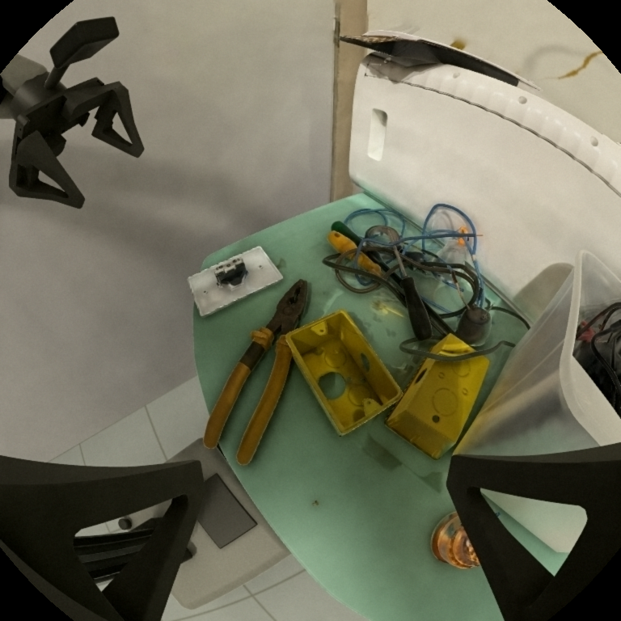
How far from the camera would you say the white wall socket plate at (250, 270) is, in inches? 14.2
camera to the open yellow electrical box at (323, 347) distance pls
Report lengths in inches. 11.5
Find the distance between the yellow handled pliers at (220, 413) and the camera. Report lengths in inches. 9.2
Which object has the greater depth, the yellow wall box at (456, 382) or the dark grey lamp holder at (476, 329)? dark grey lamp holder
